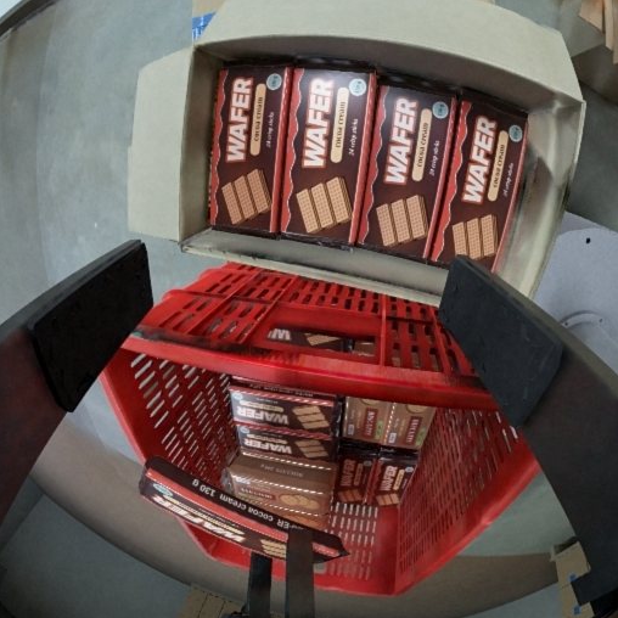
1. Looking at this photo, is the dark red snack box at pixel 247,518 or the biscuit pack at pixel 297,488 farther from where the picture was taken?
My answer is the biscuit pack.
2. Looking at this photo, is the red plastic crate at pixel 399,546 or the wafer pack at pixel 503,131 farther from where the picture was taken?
My answer is the red plastic crate.
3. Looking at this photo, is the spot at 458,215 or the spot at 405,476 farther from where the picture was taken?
My answer is the spot at 405,476.
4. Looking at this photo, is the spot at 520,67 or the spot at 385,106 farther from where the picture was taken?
My answer is the spot at 385,106.
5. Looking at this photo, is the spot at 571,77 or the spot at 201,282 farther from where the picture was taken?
My answer is the spot at 201,282.
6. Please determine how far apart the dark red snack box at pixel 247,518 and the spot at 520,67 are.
I'd say 0.447 meters.
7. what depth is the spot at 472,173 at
The camera is 0.278 meters from the spot at 472,173.
